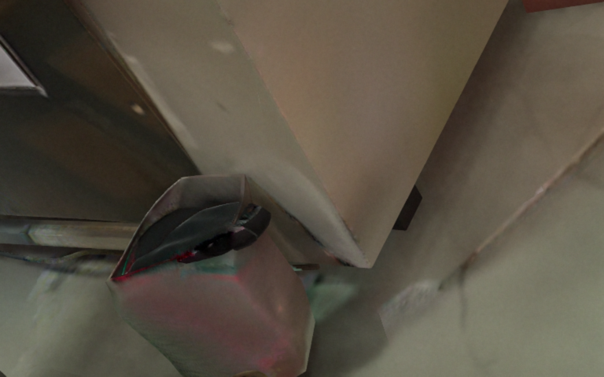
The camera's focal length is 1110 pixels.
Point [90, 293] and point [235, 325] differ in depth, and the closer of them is point [235, 325].
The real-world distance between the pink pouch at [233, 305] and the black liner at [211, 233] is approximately 10 centimeters.
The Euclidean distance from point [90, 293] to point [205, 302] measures 51 centimeters.
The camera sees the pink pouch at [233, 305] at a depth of 126 centimeters.
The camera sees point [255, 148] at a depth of 123 centimeters.
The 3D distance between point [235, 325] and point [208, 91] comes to 28 centimeters.
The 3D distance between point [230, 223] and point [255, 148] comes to 9 centimeters.
